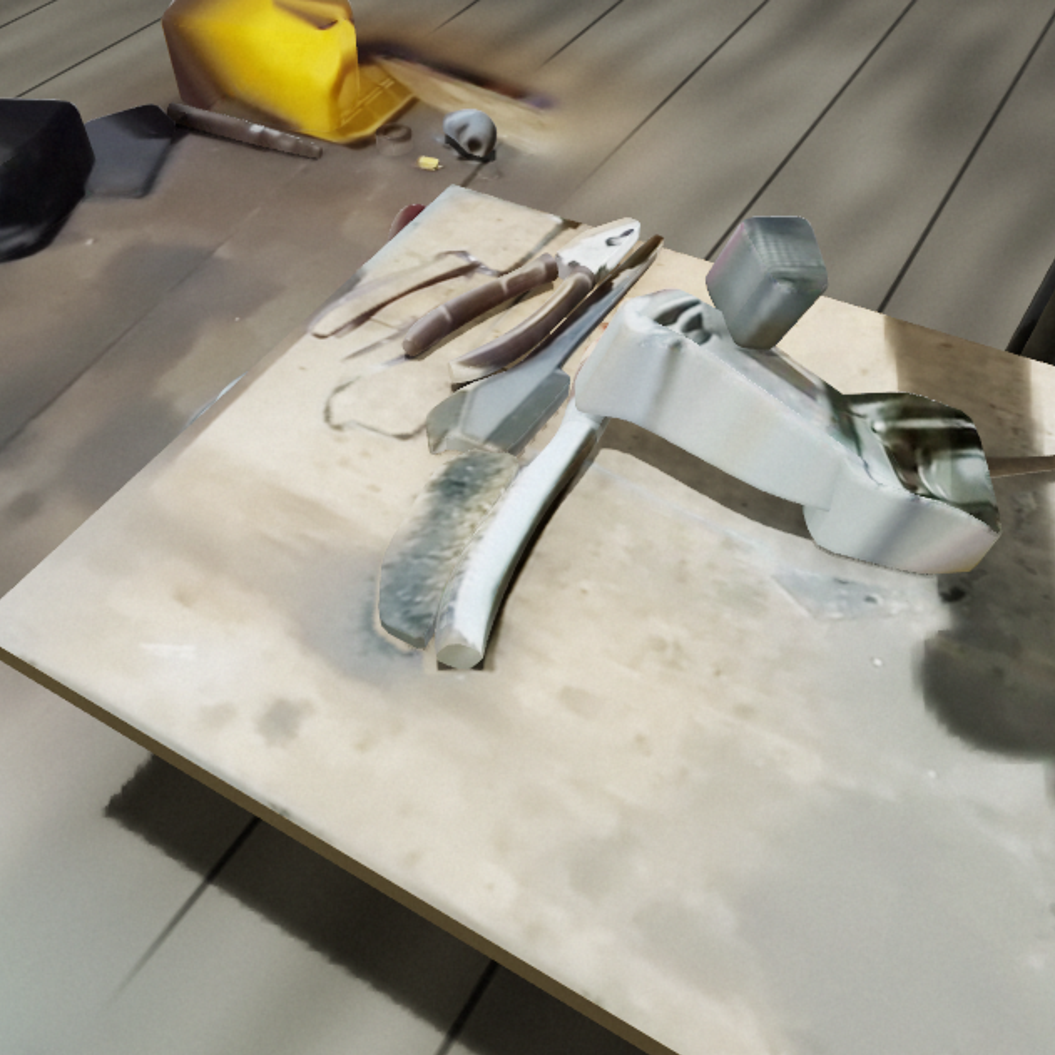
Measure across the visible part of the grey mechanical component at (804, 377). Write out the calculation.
Physical size ≈ 18.5 cm
Endpoints: (651, 292), (991, 481)
Size in pixels = √((991 − 651)² + (481 − 292)²) = 389 px
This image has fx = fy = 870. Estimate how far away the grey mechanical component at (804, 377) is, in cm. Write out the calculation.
Depth = focal length × physical size ÷ size in pixels = 870 × 18.5 ÷ 389 = 41.4 cm
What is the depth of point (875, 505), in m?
0.399
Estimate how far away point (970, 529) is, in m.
0.395
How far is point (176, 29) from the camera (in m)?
1.089
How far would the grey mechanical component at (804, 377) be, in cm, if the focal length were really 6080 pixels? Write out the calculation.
Depth = focal length × physical size ÷ size in pixels = 6080 × 18.5 ÷ 389 = 289.2 cm
